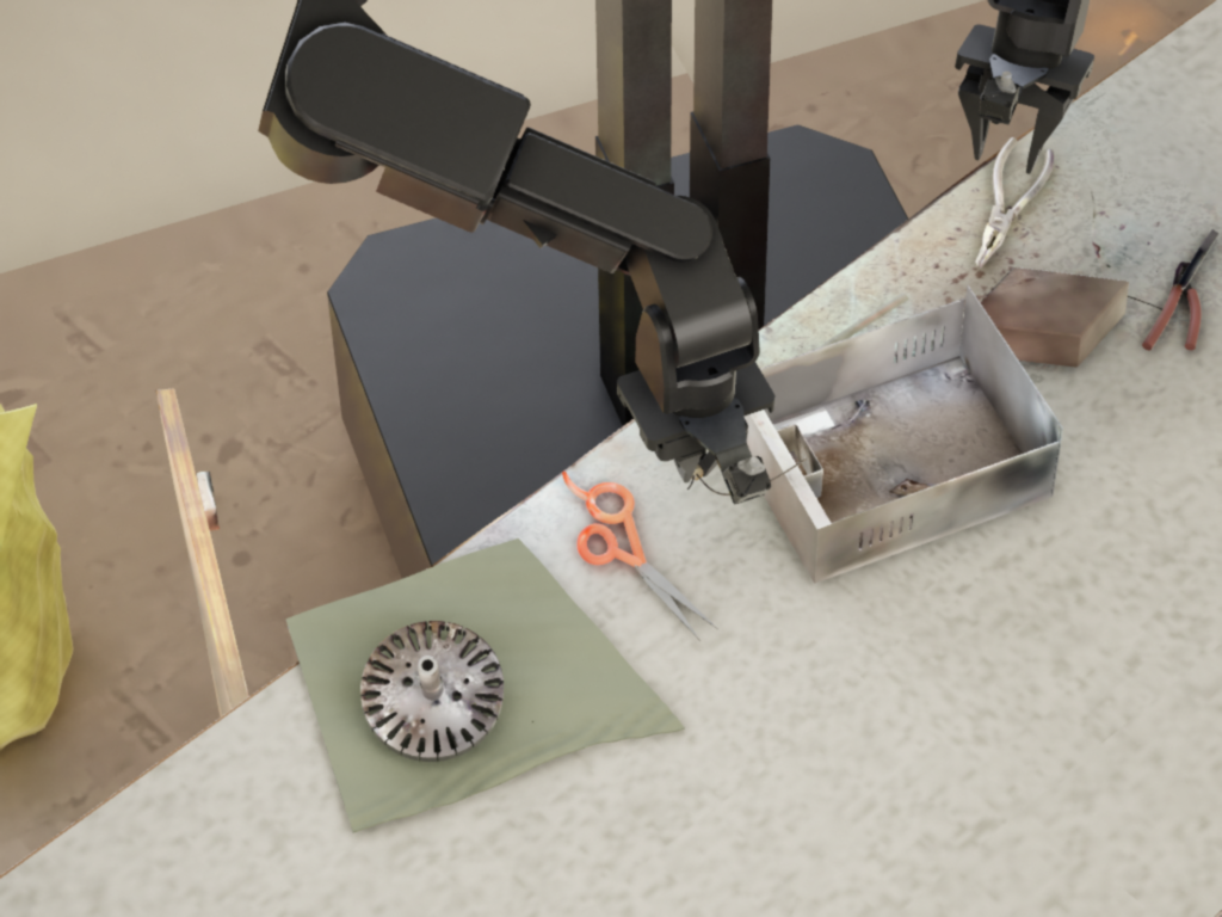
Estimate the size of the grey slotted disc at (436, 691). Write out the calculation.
True size ≈ 10.7 cm
Endpoints: (360, 691), (503, 691)
Size in pixels = 503 - 360 = 143 px
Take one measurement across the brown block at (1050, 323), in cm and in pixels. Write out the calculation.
True size ≈ 7.7 cm
Endpoints: (1045, 364), (1057, 272)
Size in pixels = √((1057 - 1045)² + (364 - 272)²) = 93 px
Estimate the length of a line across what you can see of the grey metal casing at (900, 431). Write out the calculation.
True size ≈ 17.9 cm
Endpoints: (861, 333), (943, 537)
Size in pixels = √((943 - 861)² + (537 - 333)²) = 220 px
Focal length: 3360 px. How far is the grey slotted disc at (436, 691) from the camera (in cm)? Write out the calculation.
Depth = focal length · true size / size in pixels = 3360 · 10.7 / 143 = 251.4 cm
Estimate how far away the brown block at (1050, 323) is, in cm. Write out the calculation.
Depth = focal length · true size / size in pixels = 3360 · 7.7 / 93 = 278.2 cm
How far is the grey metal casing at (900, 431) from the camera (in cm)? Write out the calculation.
Depth = focal length · true size / size in pixels = 3360 · 17.9 / 220 = 273.4 cm
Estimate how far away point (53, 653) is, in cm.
337.4
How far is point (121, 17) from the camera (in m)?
4.088
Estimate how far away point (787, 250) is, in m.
3.506
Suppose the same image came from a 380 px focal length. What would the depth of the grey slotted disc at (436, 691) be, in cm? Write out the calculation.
Depth = focal length · true size / size in pixels = 380 · 10.7 / 143 = 28.4 cm
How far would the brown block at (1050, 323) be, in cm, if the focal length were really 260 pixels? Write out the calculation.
Depth = focal length · true size / size in pixels = 260 · 7.7 / 93 = 21.5 cm
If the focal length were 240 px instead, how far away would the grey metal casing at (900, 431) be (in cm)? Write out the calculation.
Depth = focal length · true size / size in pixels = 240 · 17.9 / 220 = 19.5 cm
